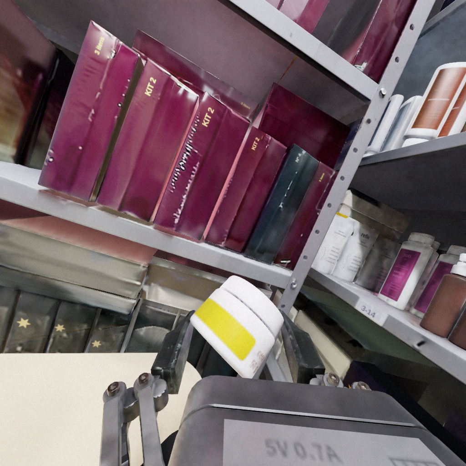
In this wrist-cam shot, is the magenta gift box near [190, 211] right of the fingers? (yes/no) No
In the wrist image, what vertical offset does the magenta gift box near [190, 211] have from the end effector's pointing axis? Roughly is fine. Up: 7 centimetres
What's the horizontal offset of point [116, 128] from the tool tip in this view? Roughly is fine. Left: 16 centimetres
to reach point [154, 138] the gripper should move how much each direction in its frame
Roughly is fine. Left: 12 centimetres, up: 18 centimetres, forward: 15 centimetres
